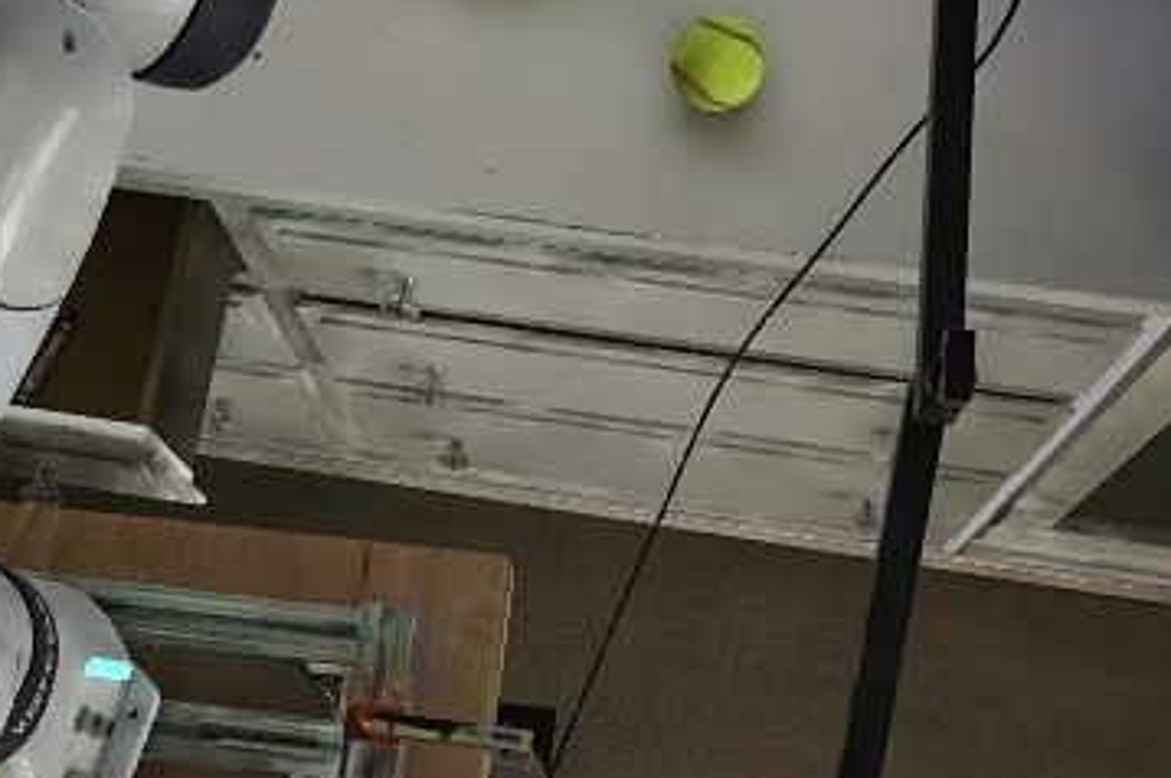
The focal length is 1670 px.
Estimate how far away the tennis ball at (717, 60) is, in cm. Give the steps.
True size: about 6.2 cm
Endpoints: (717, 13), (717, 111)
Size in pixels = 111 - 13 = 98 px
Depth = focal length * true size / size in pixels = 1670 * 6.2 / 98 = 105.7 cm
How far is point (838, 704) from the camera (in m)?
1.904
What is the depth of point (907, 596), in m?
0.807
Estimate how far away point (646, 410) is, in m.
1.530
